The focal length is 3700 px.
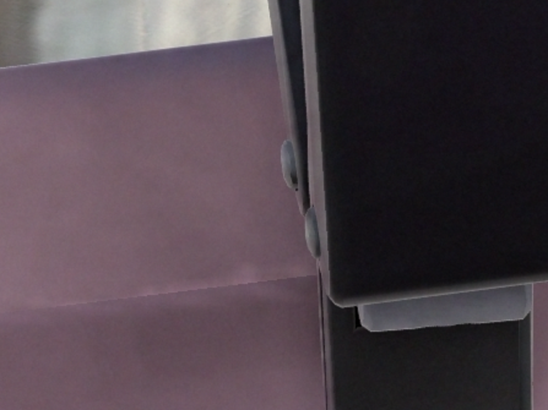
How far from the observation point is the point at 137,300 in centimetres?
41.3

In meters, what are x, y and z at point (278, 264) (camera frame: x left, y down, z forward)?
(-0.001, 0.007, 0.415)

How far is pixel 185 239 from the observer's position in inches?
16.47

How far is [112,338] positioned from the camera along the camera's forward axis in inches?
16.34

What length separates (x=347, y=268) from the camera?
1.116 feet

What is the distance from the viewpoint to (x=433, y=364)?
387 millimetres

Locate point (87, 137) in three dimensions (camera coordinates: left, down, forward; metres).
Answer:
(0.022, -0.008, 0.433)

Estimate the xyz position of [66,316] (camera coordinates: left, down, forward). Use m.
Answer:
(0.023, 0.012, 0.412)

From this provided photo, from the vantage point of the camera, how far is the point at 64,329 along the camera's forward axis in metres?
0.41

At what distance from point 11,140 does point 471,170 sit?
0.11m

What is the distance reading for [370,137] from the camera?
0.33 meters

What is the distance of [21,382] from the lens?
41.8cm

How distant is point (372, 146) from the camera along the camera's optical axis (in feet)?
1.09
